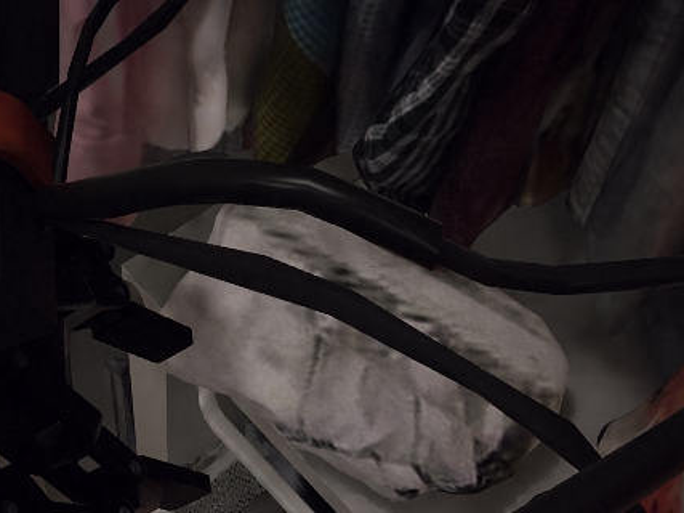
The depth of the dark red shirt at (479, 196) is 463 millimetres.
Of the spot at (410, 28) and the spot at (436, 496), the more remote from the camera is the spot at (436, 496).
The camera is separated from the spot at (258, 117) by 486 millimetres.
Looking at the spot at (178, 303) and the spot at (463, 50), the one further back is the spot at (178, 303).
The distance between the lens and the spot at (495, 492) is 519 millimetres.
From the lens, the spot at (490, 254) is about 604 millimetres away.
